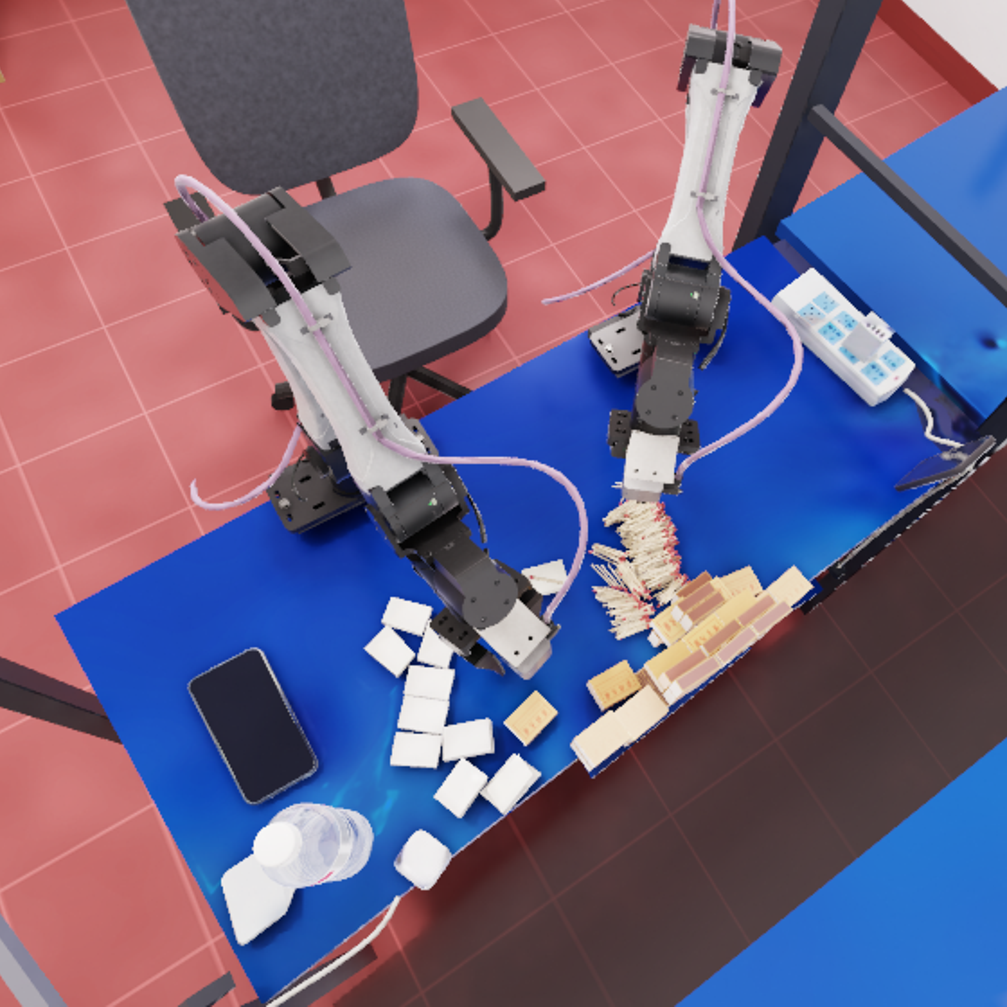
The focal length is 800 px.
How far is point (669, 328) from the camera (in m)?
0.818
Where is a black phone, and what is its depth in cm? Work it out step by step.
Location: (254, 702)
Edges: (221, 663), (285, 789)
Span in pixels = sqrt((285 - 221)**2 + (789 - 663)**2) = 141 px
True span ~ 15.9 cm
Depth = focal length * true span / span in pixels = 800 * 15.9 / 141 = 90.2 cm
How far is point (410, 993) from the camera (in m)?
1.559
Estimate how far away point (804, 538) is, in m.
1.049
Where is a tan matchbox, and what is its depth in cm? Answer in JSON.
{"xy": [540, 711], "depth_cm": 90.3}
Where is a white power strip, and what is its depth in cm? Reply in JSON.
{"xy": [815, 306], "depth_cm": 117.6}
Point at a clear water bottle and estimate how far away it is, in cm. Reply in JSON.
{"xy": [333, 849], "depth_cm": 69.4}
